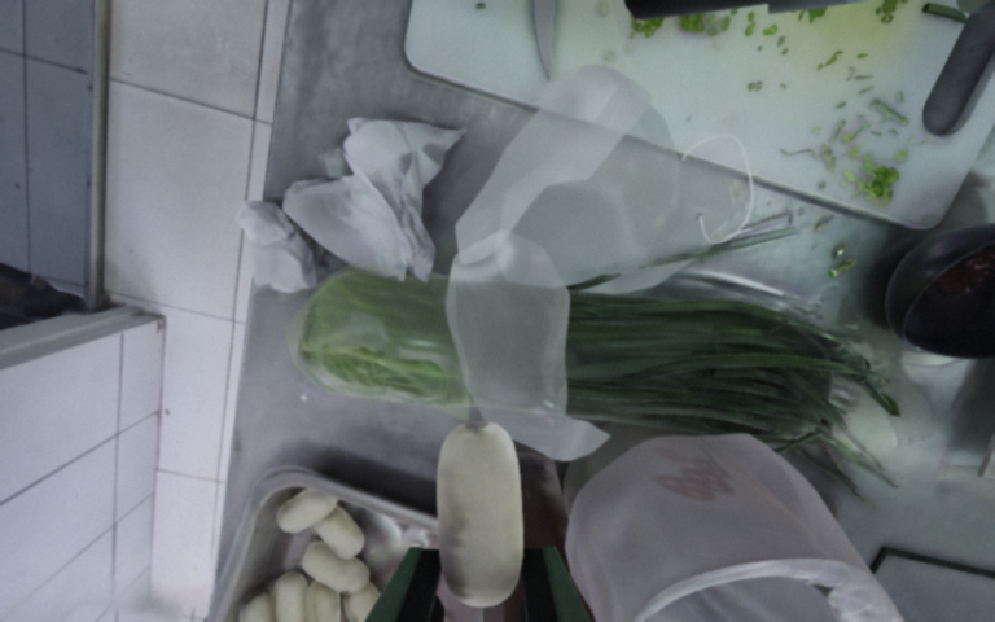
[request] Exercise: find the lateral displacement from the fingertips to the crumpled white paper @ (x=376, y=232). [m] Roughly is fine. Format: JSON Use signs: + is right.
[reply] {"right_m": -0.07}
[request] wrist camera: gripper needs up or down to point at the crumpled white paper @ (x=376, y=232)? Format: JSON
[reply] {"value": "up"}
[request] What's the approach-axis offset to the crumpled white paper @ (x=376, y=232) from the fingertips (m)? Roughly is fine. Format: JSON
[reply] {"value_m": 0.10}
